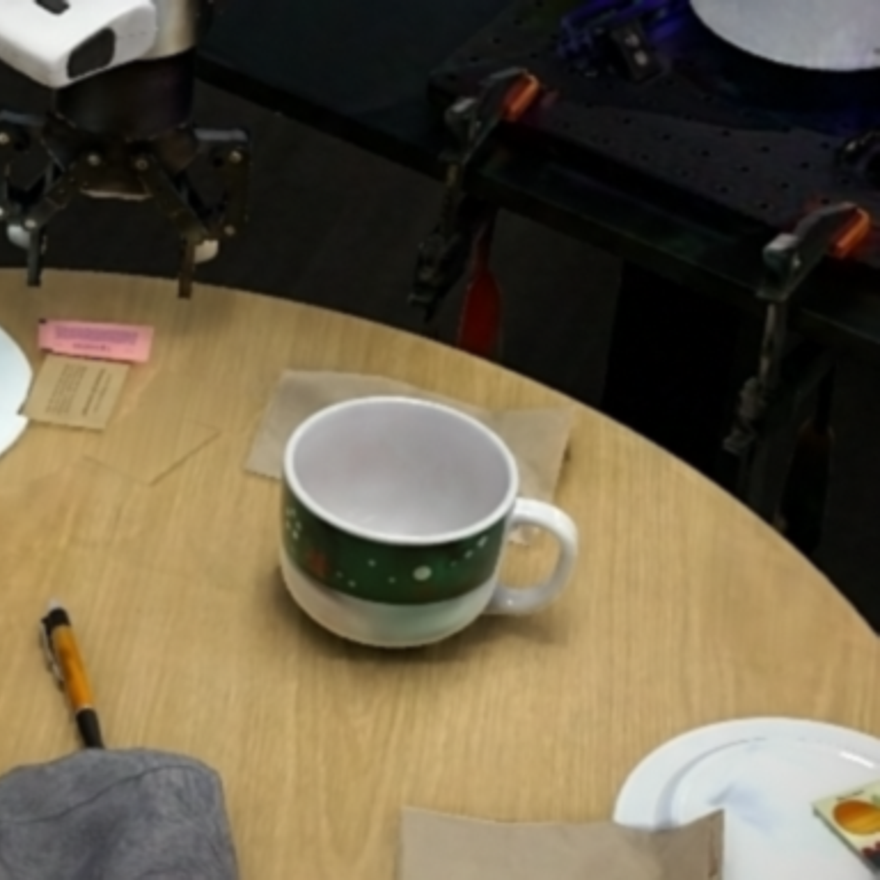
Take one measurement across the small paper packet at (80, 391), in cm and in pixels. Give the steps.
Physical size ≈ 4.6 cm
Edges: (32, 385), (116, 397)
Size in the image = √((116 - 32)² + (397 - 385)²) = 85 px
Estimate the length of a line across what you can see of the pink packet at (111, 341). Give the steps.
Physical size ≈ 6.2 cm
Edges: (39, 336), (151, 344)
Size in the image = √((151 - 39)² + (344 - 336)²) = 112 px
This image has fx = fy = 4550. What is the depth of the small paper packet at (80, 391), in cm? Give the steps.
Distance = focal length · physical size / size in the image = 4550 · 4.6 / 85 = 246.2 cm
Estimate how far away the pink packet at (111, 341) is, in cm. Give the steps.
Distance = focal length · physical size / size in the image = 4550 · 6.2 / 112 = 251.9 cm
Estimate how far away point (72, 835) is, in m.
2.152
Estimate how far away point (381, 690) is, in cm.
229.7
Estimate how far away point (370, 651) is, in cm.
232.0
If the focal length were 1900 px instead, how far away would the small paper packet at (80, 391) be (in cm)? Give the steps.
Distance = focal length · physical size / size in the image = 1900 · 4.6 / 85 = 102.8 cm
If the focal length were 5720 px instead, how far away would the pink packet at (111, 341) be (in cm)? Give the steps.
Distance = focal length · physical size / size in the image = 5720 · 6.2 / 112 = 316.6 cm
